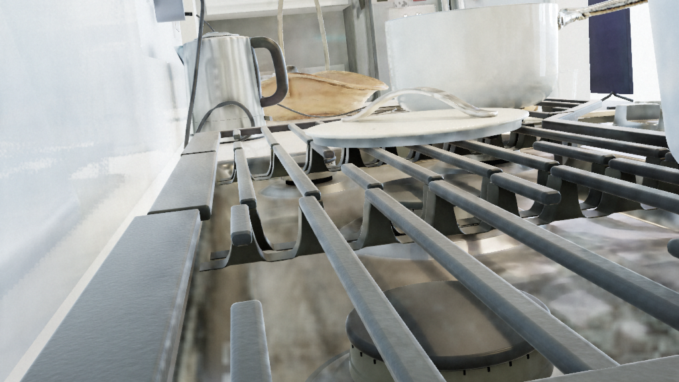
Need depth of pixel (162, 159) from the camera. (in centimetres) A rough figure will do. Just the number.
88

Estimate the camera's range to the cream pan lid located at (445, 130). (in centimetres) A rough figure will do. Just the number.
50

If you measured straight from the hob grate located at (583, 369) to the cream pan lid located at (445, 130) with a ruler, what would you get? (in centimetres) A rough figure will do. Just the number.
37

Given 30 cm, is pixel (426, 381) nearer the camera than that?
Yes

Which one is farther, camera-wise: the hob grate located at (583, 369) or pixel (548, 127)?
pixel (548, 127)

